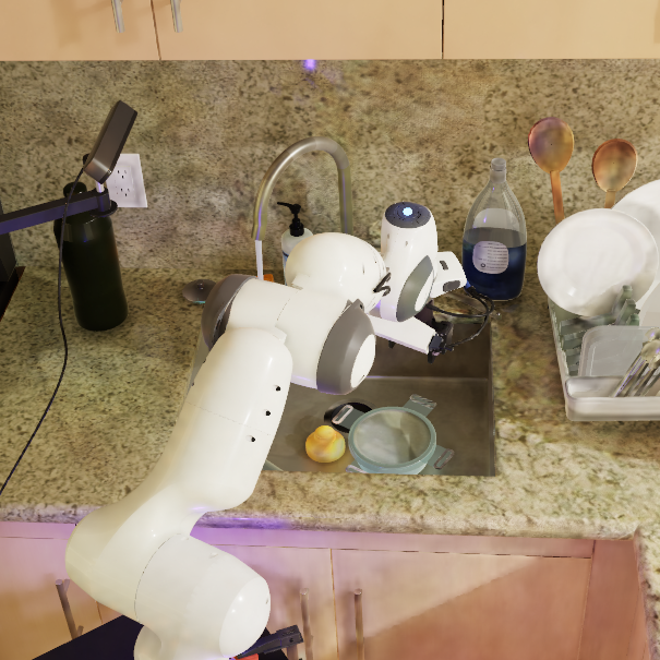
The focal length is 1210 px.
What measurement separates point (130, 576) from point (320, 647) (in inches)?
32.47

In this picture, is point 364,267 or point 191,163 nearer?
point 364,267

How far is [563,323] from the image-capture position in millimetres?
2072

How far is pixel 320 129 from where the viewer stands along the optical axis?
6.864 feet

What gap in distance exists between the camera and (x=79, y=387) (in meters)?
2.065

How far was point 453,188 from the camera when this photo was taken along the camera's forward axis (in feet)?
7.042

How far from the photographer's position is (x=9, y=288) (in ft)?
7.565

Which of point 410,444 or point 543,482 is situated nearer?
point 543,482

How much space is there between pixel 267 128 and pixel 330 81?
14.4cm

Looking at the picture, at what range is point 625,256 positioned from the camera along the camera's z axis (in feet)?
6.626

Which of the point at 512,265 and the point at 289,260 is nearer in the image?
the point at 289,260

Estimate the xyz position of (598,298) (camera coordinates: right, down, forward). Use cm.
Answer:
(45.4, -5.4, 205.4)

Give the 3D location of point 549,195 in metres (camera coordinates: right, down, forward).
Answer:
(0.387, -0.237, 2.140)

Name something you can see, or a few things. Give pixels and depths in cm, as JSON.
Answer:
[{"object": "faucet spout", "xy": [289, 157], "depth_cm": 195.4}, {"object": "soap bottle", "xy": [481, 250], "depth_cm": 212.0}, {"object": "white plate", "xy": [611, 254], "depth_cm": 202.0}]

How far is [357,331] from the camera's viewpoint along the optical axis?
55.81 inches

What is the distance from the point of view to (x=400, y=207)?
1833 mm

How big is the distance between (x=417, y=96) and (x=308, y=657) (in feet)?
3.146

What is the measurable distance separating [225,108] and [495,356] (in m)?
0.629
